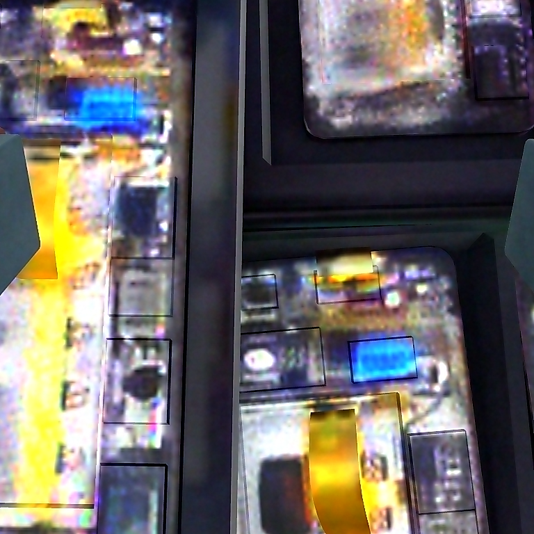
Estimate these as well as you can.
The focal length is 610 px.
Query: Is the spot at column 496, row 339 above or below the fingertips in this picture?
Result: Below
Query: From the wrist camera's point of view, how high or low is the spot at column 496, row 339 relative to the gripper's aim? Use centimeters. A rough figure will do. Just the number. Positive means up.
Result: -6
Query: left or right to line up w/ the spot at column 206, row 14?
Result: left
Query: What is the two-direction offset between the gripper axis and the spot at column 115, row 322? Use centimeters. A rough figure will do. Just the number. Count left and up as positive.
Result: [4, -5]
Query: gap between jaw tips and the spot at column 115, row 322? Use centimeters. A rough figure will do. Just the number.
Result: 7
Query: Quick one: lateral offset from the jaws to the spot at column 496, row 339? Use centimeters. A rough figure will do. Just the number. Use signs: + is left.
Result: -6
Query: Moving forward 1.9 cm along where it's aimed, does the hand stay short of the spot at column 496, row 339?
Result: Yes
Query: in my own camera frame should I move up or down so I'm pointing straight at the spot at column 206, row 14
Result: up
